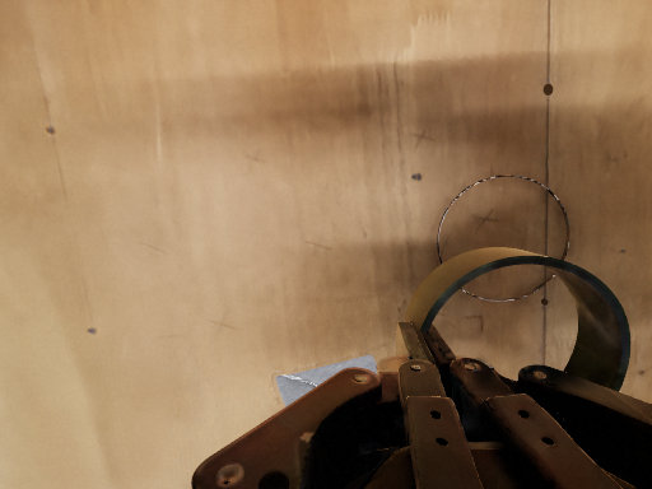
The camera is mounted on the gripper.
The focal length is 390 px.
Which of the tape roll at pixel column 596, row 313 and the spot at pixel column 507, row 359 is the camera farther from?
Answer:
spot at pixel column 507, row 359
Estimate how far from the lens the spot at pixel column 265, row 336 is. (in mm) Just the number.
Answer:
266
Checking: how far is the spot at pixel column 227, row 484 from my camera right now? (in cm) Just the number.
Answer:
7.8
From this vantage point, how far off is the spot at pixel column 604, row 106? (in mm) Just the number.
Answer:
226
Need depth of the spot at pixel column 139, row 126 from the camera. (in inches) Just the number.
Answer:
9.6
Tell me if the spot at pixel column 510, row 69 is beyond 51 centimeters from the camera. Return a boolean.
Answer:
False
